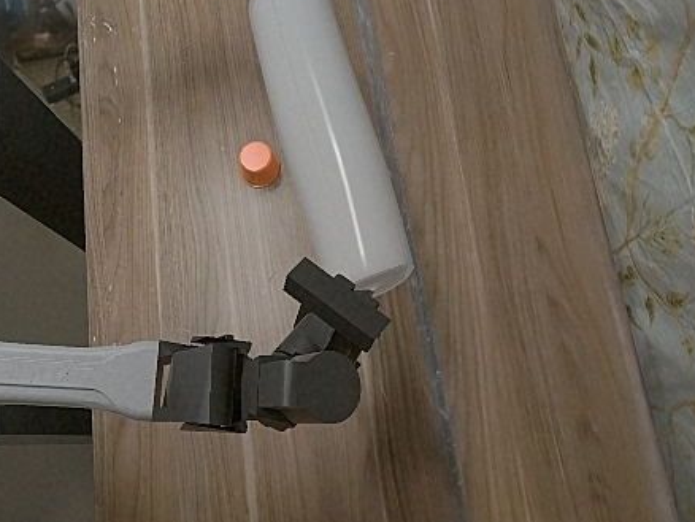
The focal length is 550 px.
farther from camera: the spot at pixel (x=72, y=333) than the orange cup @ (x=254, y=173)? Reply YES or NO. YES
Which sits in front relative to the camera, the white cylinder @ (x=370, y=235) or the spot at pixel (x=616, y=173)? The white cylinder @ (x=370, y=235)
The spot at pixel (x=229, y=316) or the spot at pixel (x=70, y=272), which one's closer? The spot at pixel (x=229, y=316)
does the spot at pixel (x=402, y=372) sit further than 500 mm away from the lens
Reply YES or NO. YES
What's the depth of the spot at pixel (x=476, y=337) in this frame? About 750 mm
